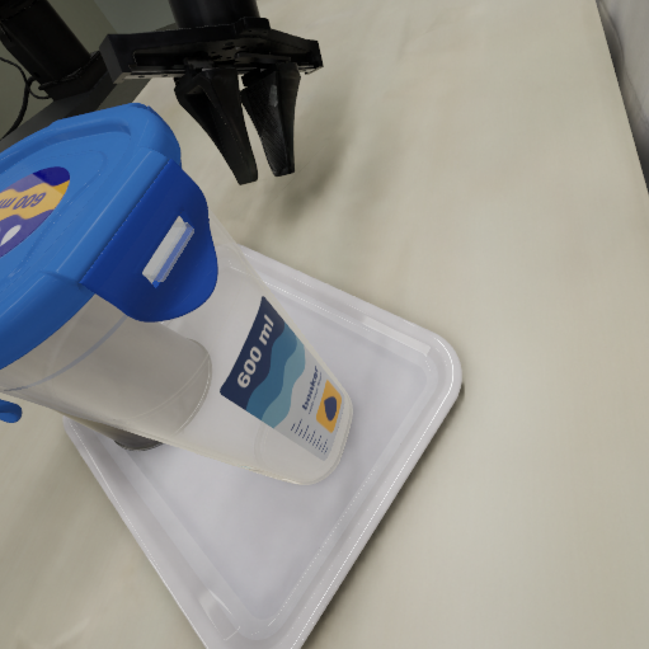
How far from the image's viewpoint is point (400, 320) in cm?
23.4

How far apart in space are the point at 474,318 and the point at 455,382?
0.05 metres

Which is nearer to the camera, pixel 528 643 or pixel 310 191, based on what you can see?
pixel 528 643

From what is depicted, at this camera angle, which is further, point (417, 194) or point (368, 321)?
point (417, 194)

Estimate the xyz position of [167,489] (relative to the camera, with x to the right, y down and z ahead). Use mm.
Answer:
(-97, 103, 247)

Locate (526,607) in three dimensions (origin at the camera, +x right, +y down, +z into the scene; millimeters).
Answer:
(85, 118, 151)

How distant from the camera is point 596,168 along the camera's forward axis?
0.827 ft

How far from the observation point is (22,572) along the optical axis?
25.9cm

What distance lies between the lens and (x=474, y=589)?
0.16 meters

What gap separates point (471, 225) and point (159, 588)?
0.976ft

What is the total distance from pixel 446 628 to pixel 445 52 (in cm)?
49.8

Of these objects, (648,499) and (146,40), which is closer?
(648,499)

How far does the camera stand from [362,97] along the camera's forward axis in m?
0.42

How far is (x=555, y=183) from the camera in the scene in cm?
25.9

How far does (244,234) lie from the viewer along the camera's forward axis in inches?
14.35

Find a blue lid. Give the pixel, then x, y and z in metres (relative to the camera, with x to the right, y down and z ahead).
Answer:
[32,205], at (-0.069, -0.028, 0.097)

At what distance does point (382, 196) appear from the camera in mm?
320

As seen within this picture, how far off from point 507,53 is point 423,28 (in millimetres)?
141
